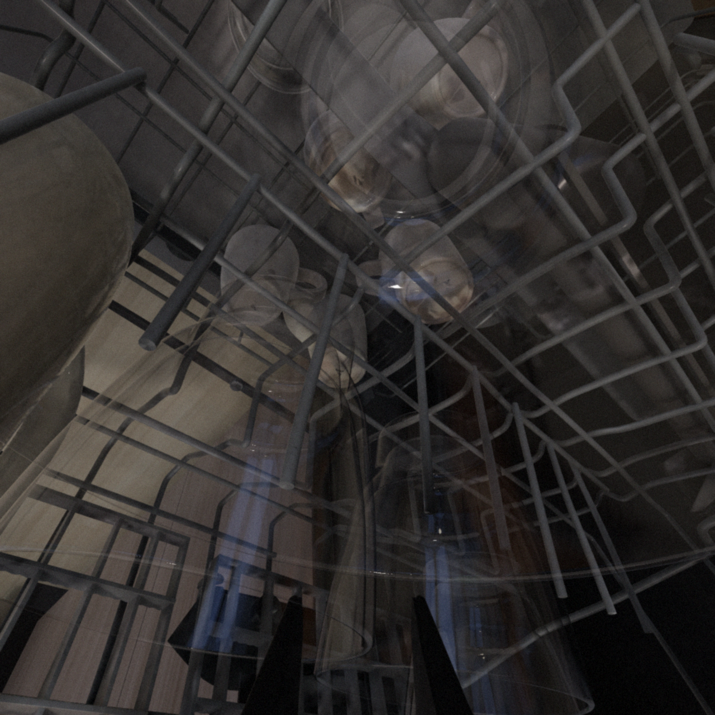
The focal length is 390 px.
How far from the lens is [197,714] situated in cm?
41.0

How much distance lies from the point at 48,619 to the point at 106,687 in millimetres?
1356

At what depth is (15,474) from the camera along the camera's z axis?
115 millimetres

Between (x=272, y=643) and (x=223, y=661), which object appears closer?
(x=272, y=643)

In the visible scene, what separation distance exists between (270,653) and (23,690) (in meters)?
1.319

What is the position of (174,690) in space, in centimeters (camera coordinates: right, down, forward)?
(-21.7, 39.3, 46.4)

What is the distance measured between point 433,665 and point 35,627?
1.610 metres

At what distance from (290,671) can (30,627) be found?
1625mm

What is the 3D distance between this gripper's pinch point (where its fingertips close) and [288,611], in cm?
1.9

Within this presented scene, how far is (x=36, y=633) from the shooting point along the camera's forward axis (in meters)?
1.110

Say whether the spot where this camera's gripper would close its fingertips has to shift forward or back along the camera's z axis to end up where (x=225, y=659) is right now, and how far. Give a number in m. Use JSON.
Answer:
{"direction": "forward", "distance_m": 0.073}

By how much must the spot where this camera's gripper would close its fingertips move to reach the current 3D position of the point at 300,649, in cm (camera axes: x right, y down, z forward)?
(-1.4, 0.7, -0.4)

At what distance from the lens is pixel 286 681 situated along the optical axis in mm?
81

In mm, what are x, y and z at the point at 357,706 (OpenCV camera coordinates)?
(0, 180, 203)

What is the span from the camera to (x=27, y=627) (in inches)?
45.92

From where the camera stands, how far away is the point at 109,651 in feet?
0.521

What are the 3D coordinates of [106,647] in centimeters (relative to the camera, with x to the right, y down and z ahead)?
(-10.2, 11.8, 16.0)

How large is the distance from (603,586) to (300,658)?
0.129 meters

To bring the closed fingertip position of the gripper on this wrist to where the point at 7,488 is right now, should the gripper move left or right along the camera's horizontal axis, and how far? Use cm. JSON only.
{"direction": "left", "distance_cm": 9.9}

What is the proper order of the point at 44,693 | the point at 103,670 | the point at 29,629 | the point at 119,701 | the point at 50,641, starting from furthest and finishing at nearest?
the point at 29,629 > the point at 50,641 > the point at 119,701 > the point at 103,670 > the point at 44,693

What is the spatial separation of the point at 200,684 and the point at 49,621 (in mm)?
978

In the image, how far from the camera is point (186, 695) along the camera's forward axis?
0.160 metres

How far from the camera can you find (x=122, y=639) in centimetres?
15.3

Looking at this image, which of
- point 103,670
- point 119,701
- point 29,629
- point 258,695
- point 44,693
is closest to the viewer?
point 258,695

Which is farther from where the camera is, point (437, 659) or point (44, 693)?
point (44, 693)

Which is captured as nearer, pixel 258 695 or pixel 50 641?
pixel 258 695

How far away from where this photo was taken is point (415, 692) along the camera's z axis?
0.094 meters
